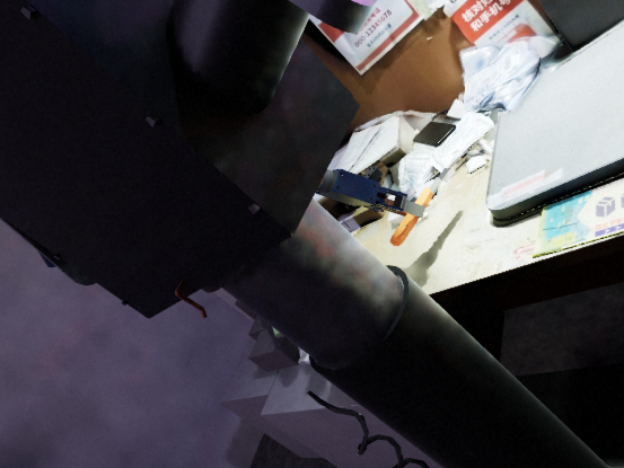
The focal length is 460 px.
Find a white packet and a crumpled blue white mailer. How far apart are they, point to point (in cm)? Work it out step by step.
White packet: pixel (358, 144), depth: about 122.9 cm
Crumpled blue white mailer: pixel (497, 70), depth: about 101.0 cm
Gap across the image: about 29.6 cm
Depth gap = 122.9 - 101.0 = 21.9 cm
Distance = sqrt(gap across the image^2 + depth gap^2) = sqrt(29.6^2 + 21.9^2) = 36.8 cm
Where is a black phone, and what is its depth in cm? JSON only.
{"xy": [439, 133], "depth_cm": 109.1}
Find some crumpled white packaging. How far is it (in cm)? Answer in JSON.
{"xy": [457, 116], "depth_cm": 109.2}
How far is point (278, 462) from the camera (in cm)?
217.4
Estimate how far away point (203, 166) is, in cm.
31.0
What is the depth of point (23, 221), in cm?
47.1
